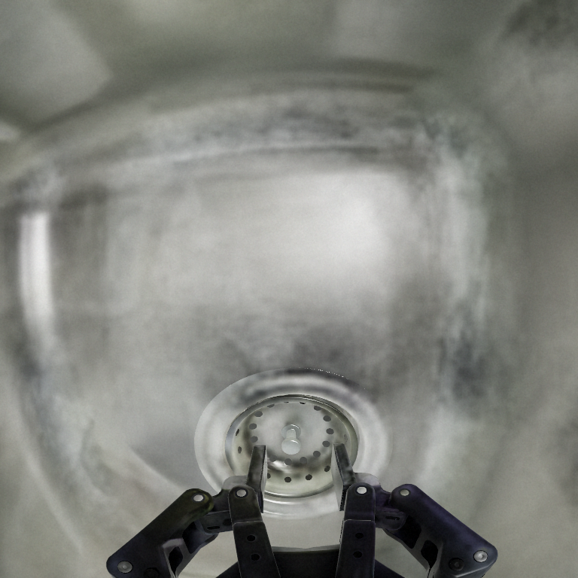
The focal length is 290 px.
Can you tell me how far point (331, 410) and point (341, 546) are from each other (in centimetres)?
8.8

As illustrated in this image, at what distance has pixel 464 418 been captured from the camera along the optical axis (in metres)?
0.134

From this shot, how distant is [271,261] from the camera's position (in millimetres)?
140

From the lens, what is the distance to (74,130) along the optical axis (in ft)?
0.343

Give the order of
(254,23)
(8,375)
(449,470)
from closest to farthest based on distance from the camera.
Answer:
(254,23)
(8,375)
(449,470)

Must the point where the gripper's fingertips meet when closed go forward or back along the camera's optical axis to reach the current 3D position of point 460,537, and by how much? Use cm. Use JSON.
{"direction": "back", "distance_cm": 8.5}

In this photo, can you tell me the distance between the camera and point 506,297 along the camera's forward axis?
0.372 feet

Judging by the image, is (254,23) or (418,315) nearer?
(254,23)

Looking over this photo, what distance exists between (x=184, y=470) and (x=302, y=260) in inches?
6.00

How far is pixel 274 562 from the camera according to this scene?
6.2 centimetres

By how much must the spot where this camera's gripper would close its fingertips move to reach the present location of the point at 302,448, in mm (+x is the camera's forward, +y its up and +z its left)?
(37, -19, -4)

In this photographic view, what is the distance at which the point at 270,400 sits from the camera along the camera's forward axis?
0.503 ft

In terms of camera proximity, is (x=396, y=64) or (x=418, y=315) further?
(x=418, y=315)

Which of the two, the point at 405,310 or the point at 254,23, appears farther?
the point at 405,310

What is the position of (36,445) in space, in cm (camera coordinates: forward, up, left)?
(11.5, -10.4, 16.7)

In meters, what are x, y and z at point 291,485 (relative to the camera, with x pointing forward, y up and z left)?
(0.170, -0.139, -0.002)

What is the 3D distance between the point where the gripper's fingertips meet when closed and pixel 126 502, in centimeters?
15.1

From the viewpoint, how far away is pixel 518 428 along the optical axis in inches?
3.79

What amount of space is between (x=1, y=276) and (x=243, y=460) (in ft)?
0.650

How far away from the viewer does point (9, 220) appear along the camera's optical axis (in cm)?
11.1

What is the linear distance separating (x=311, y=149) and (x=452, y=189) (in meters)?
0.079

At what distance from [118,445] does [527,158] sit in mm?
283

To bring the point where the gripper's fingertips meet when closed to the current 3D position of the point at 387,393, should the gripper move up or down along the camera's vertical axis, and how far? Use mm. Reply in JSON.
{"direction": "up", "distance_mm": 38}

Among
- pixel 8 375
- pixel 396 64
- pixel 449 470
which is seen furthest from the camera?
pixel 449 470

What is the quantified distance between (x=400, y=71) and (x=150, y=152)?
127 millimetres

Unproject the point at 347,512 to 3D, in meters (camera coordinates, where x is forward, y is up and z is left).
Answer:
(0.088, -0.089, -0.023)

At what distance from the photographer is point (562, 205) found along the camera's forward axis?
72mm
